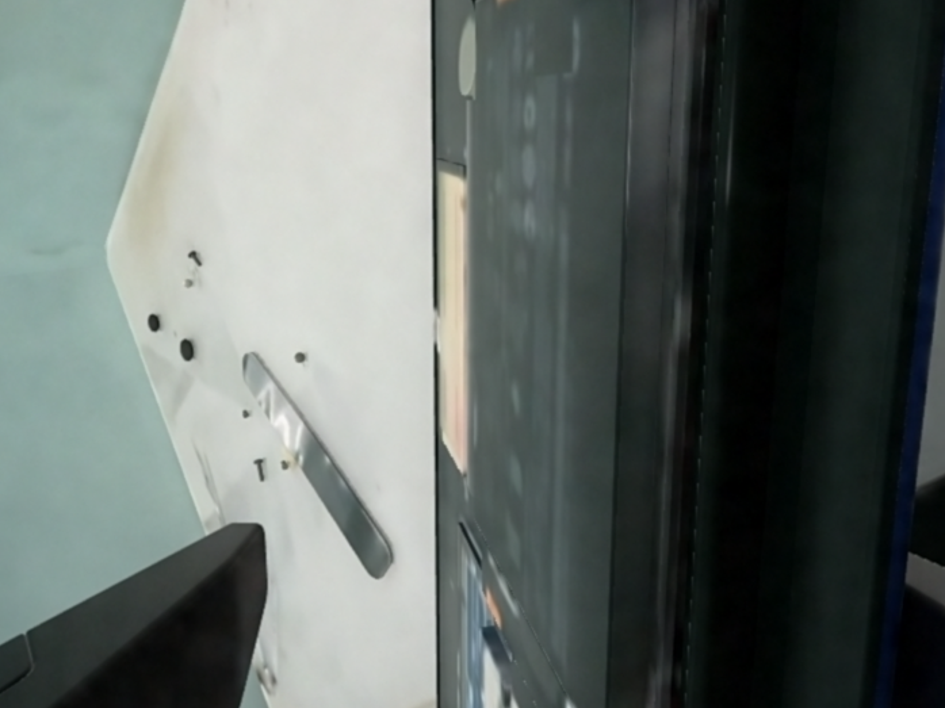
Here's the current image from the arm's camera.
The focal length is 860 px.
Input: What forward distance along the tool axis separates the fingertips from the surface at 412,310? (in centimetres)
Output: Approx. 17 cm.
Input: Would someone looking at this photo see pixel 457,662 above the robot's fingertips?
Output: No.
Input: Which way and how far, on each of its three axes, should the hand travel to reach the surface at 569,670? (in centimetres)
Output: 1 cm right, 2 cm down, 1 cm forward.
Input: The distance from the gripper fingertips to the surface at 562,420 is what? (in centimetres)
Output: Approx. 2 cm.
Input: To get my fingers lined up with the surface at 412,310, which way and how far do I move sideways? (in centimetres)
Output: 3 cm left.
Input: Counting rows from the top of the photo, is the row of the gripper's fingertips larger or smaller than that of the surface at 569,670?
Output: Smaller.
